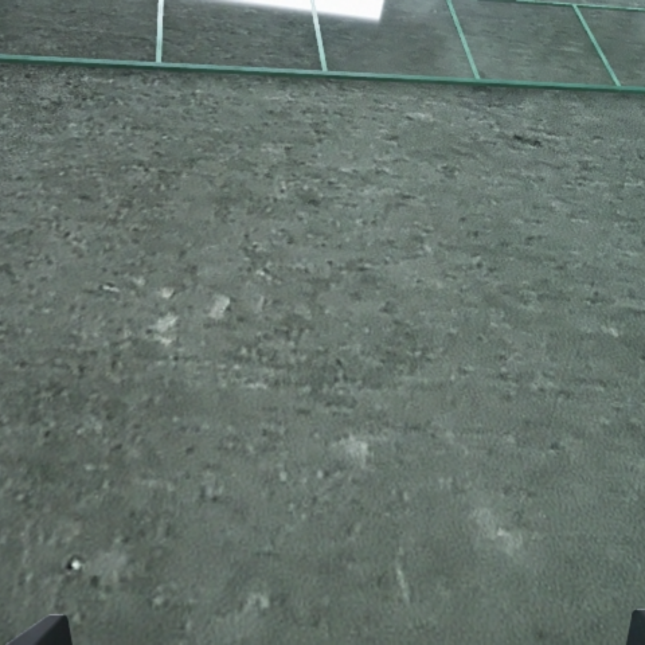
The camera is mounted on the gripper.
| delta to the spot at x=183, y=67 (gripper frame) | left: 4 inches, then up: 4 inches, then forward: 13 inches |
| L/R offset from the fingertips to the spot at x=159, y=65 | left: 4 inches |
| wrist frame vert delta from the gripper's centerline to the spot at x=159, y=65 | up: 4 inches |
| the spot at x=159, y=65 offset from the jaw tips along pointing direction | 13 inches |
